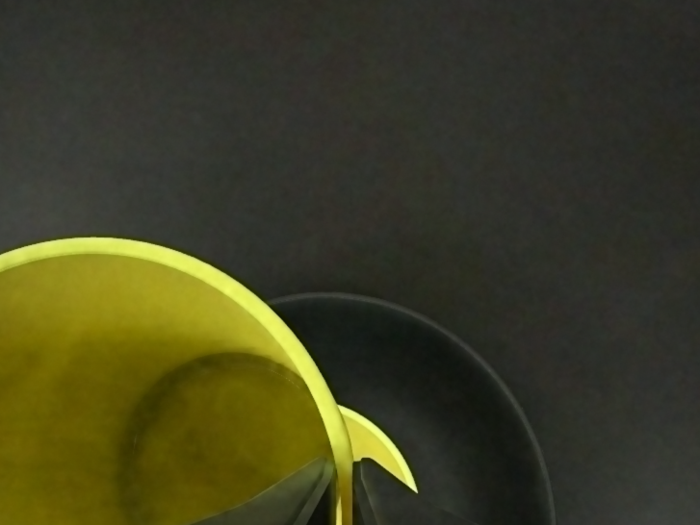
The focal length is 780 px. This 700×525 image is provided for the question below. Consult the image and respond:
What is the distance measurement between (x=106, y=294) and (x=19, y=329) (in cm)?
1.5

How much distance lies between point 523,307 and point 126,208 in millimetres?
208

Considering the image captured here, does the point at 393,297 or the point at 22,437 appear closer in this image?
the point at 22,437

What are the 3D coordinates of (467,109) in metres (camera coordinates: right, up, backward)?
(0.060, 0.078, -0.393)

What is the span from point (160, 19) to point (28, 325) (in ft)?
1.113

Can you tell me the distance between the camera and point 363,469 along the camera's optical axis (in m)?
0.091

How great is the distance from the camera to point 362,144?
0.396 m

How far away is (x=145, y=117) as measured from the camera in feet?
1.371

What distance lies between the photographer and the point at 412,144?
39.2 cm

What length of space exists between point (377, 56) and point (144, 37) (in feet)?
0.433

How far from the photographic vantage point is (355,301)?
307 mm

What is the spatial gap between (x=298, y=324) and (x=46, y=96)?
213 mm

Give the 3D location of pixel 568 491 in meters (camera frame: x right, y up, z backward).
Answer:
(0.096, -0.100, -0.338)

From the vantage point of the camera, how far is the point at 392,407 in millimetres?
350

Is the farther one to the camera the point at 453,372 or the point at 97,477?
the point at 453,372

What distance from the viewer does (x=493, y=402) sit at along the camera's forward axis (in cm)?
30.6

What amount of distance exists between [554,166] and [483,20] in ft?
0.293

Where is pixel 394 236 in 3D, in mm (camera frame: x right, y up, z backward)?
(22, 13, -380)

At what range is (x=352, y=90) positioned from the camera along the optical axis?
1.328 ft

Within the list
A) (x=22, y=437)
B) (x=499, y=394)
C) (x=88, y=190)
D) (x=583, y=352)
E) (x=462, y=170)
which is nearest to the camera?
(x=22, y=437)

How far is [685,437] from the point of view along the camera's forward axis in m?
0.337

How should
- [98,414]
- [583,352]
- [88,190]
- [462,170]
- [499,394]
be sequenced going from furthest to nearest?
[88,190] > [462,170] > [583,352] > [499,394] > [98,414]

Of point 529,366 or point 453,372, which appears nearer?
point 453,372
